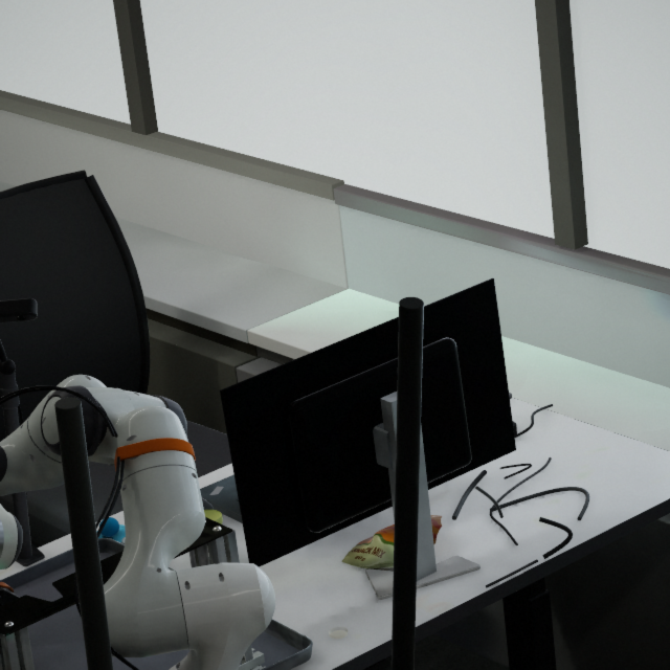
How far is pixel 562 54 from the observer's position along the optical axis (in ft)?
17.414

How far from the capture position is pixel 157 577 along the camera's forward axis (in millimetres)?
3567

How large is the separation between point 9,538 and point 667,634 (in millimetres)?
1584

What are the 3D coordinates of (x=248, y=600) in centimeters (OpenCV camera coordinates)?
(-11.7, 36.0, 356.1)

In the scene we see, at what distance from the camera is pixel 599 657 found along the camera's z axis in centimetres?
527.7

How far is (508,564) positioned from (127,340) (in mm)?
1636

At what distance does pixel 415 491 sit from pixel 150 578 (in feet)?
1.260

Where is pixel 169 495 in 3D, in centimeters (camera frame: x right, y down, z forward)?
(-22.8, 22.1, 361.5)

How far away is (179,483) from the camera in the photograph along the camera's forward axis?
3629 mm

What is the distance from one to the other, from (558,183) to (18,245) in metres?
1.187

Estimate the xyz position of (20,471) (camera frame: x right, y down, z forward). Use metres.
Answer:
(-0.465, 0.202, 3.883)

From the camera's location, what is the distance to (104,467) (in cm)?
565.2

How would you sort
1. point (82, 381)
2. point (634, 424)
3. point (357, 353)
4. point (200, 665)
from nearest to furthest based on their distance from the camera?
1. point (200, 665)
2. point (82, 381)
3. point (357, 353)
4. point (634, 424)

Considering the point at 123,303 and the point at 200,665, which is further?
the point at 123,303

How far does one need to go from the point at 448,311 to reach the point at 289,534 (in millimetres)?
464

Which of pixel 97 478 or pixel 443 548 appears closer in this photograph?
pixel 443 548

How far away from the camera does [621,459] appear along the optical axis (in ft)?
15.706

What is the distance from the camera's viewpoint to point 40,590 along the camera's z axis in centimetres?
453.8

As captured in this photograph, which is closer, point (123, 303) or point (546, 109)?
point (546, 109)

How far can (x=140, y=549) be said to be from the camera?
3585 millimetres

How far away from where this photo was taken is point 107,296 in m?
5.798

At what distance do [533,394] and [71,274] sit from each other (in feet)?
3.510

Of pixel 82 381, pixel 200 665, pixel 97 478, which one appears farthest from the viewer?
pixel 97 478
